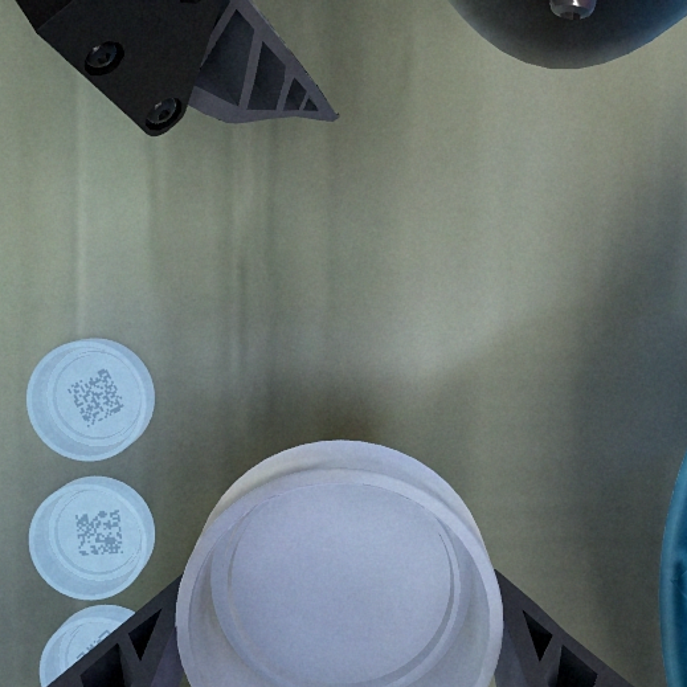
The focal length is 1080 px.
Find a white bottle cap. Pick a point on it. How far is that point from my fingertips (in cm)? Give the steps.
Where the fingertips would meet: pixel (341, 583), depth ≈ 13.5 cm
White bottle cap: pixel (369, 598), depth ≈ 13.5 cm
Ahead = object depth - fingertip depth = 13.5 - 13.5 = 0.0 cm
Right of the fingertips ≈ 0.4 cm
Down from the fingertips ≈ 0.2 cm
Total distance = sqrt(ahead^2 + right^2 + down^2) = sqrt(0.0^2 + 0.4^2 + 0.2^2) = 0.4 cm
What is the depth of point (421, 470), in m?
0.127
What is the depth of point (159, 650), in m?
0.116
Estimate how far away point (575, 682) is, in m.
0.117
